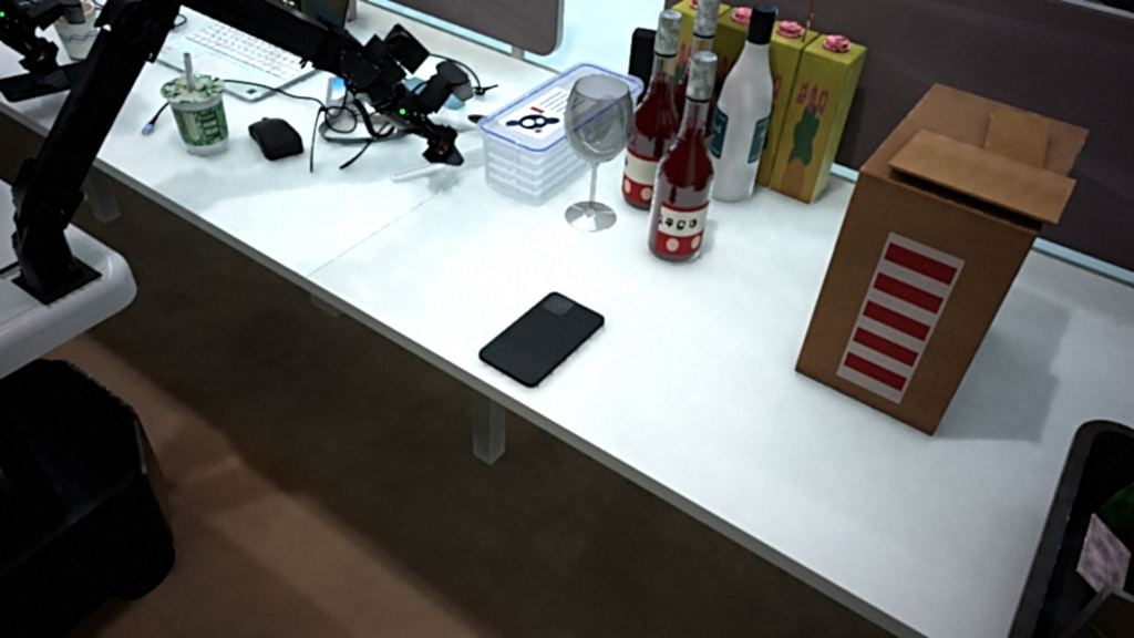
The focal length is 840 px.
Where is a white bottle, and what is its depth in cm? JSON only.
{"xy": [745, 122], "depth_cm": 122.6}
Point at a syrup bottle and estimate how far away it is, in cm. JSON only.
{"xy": [691, 196], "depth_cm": 112.1}
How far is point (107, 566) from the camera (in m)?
1.437
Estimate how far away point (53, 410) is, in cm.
152.1
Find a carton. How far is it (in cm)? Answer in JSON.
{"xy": [896, 255], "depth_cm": 88.1}
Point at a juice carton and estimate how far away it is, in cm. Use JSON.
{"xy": [825, 109], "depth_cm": 122.8}
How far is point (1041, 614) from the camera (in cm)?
81.2
